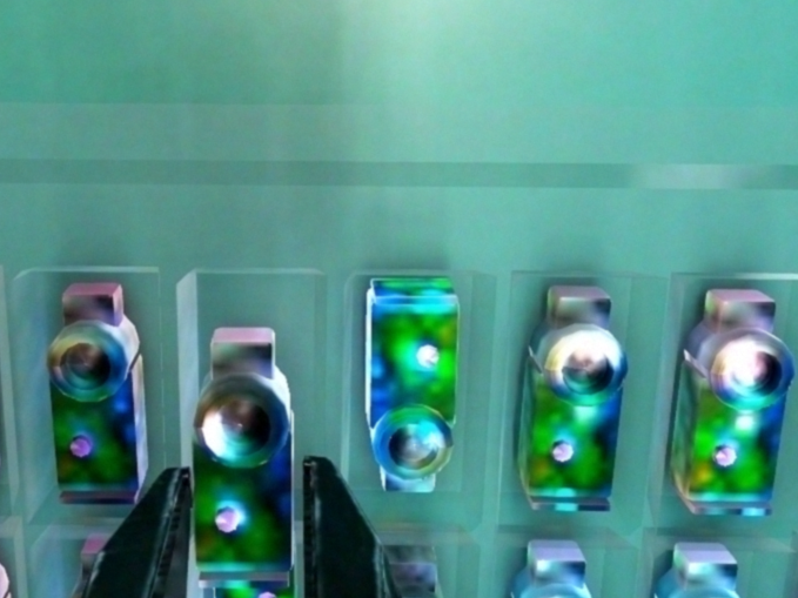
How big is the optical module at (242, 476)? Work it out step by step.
Real size ≈ 3.4 cm
Endpoints: (242, 328), (242, 588)
Apparent size = 588 - 328 = 260 px
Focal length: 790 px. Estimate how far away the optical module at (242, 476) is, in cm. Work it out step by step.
Depth = focal length * real size / apparent size = 790 * 3.4 / 260 = 10.3 cm
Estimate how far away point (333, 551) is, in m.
0.084
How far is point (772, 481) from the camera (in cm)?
11.9
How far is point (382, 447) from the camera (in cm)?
11.6
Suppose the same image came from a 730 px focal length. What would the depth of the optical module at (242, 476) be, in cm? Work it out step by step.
Depth = focal length * real size / apparent size = 730 * 3.4 / 260 = 9.5 cm
